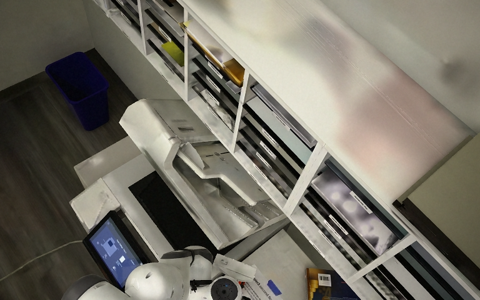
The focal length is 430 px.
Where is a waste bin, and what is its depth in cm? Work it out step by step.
Position in the image: (94, 104)
Edges: (64, 57), (106, 122)
Span in the image = sqrt((106 - 64)**2 + (122 - 57)**2) = 77 px
True span ~ 49.8 cm
Distance from the camera = focal length * true span / span in the image = 430 * 49.8 / 77 = 278.1 cm
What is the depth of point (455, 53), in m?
0.910
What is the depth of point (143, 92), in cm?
280.1
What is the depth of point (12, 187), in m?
2.681
